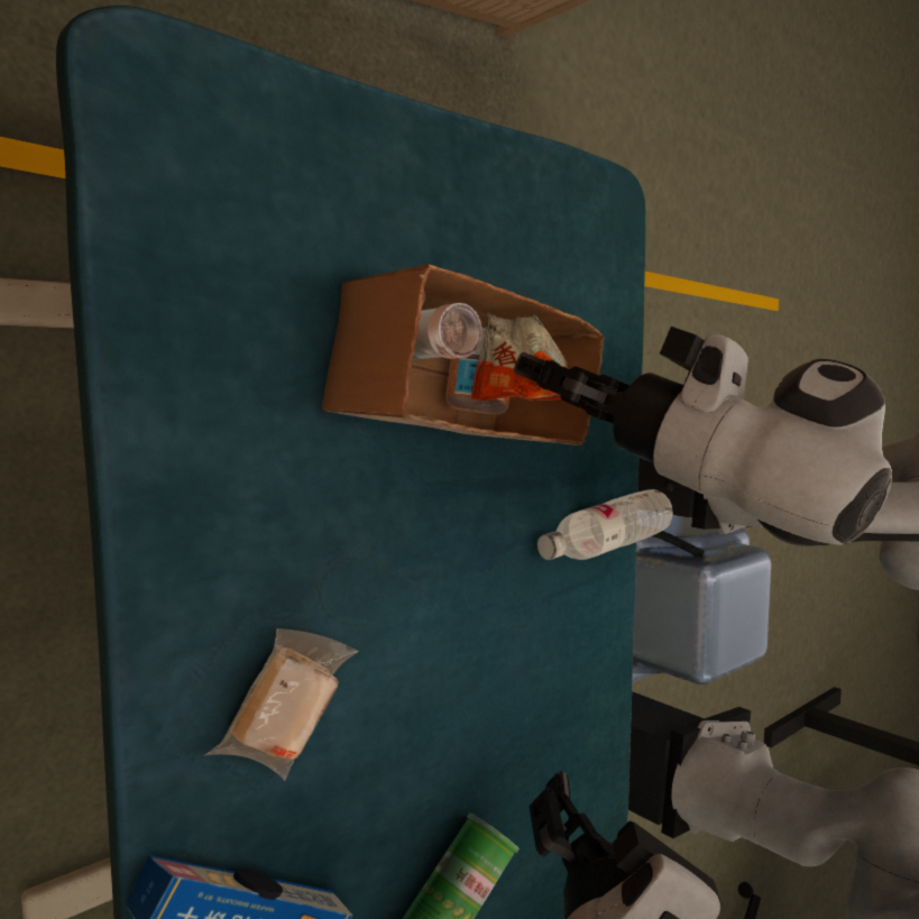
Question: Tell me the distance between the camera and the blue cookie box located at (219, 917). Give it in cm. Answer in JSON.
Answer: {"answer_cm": 69.7}

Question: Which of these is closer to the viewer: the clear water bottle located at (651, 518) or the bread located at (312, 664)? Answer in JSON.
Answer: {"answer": "bread"}

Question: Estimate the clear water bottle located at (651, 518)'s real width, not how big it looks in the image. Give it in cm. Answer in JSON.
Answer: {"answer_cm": 6.2}

